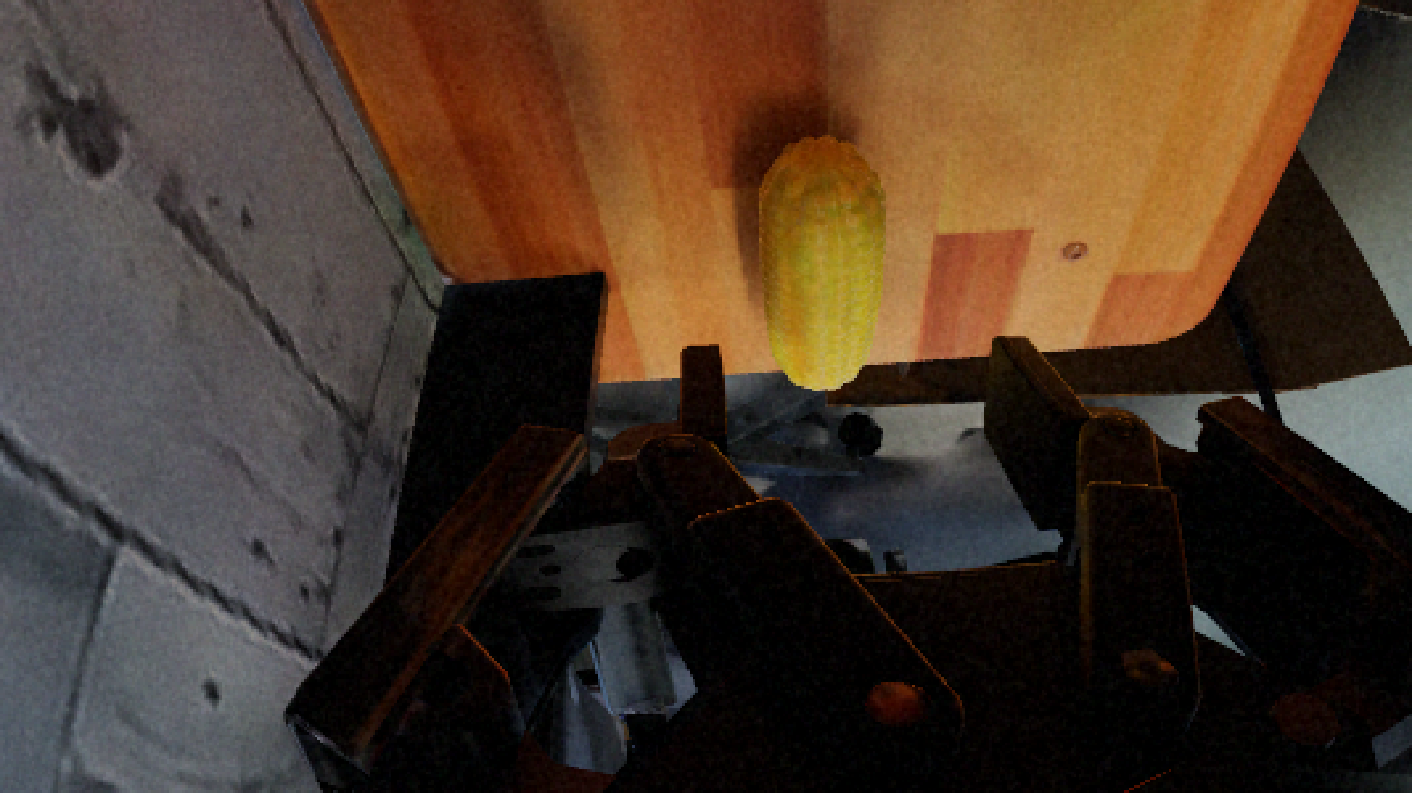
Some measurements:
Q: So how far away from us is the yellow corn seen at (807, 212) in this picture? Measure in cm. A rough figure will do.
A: about 19 cm
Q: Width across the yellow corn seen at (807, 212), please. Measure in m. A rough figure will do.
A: about 0.03 m
